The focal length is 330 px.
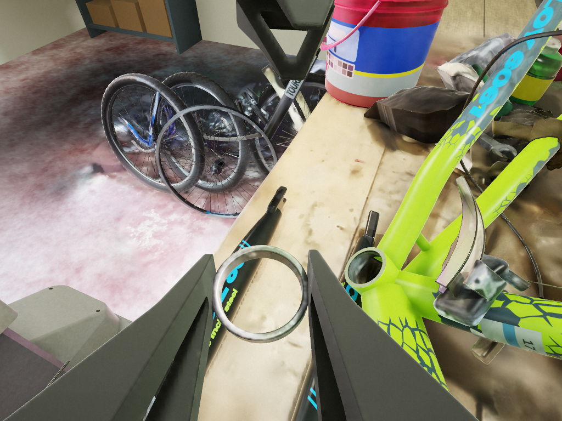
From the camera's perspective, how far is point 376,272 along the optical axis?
0.318 m

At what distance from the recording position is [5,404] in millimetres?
538

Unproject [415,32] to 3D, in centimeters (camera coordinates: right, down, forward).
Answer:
(20.2, -26.9, 49.2)

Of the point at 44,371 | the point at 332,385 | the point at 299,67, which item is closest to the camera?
the point at 332,385

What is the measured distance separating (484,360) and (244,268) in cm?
21.1

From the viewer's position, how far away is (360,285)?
10.98 inches

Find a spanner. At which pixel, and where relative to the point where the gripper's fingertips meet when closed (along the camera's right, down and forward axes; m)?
(494, 148), offset (0.328, -0.113, 0.373)

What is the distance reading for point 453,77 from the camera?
0.423 metres

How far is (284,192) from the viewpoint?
390 millimetres

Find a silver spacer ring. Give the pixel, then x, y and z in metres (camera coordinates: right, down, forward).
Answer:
(299,316), at (0.006, 0.036, 0.110)

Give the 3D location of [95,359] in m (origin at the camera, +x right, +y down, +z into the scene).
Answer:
(-0.037, 0.030, 0.064)

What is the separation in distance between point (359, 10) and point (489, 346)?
0.464m

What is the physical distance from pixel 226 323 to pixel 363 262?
0.223 metres

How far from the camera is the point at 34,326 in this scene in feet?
2.690

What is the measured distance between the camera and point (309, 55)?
7.86 inches

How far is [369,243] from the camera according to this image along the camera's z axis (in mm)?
348

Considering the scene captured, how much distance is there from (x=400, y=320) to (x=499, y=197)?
18.2 centimetres

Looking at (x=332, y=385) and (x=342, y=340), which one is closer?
(x=342, y=340)

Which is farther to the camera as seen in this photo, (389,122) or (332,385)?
(389,122)
